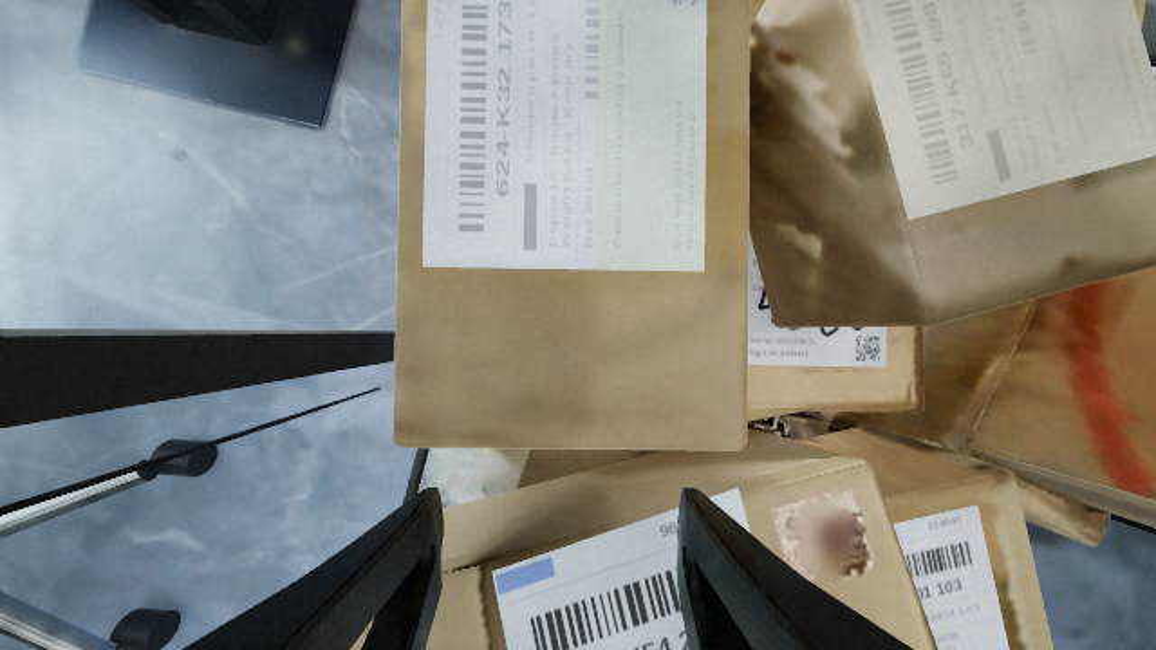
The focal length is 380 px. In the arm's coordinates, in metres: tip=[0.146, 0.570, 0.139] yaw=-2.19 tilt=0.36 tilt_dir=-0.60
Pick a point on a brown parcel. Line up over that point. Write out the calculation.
Brown parcel: at (512, 282)
Spot straight below the gripper: (565, 418)
Error right in the image ≈ -0.013 m
Error up in the image ≈ 0.056 m
Image right, in the arm's axes = (cos(yaw), sin(yaw)) = (cos(-2.19), sin(-2.19)) = (-0.580, -0.814)
Image up, in the arm's axes = (-sin(yaw), cos(yaw)) = (0.814, -0.580)
Move = error right × image right + error up × image up = -0.013 × (-0.580, -0.814) + 0.056 × (0.814, -0.580) = (0.053, -0.022) m
New position = tip + move = (0.146, 0.570) + (0.053, -0.022) = (0.199, 0.548) m
Length of the move = √(0.053² + (-0.022)²) = 0.057 m
Already lined up (within 0.02 m)? 0.057 ≥ 0.02, so no
